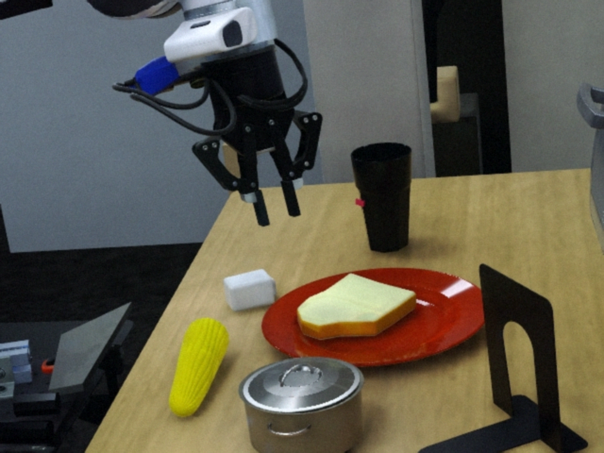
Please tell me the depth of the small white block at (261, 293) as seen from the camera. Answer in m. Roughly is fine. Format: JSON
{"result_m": 1.6}
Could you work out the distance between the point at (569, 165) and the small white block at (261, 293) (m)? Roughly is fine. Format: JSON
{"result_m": 1.3}
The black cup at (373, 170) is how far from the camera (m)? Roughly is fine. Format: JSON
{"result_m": 1.6}
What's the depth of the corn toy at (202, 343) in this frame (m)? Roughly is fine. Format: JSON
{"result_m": 1.4}
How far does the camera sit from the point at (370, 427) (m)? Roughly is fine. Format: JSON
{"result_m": 1.3}
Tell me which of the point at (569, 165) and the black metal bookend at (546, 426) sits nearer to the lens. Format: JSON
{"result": "black metal bookend at (546, 426)"}
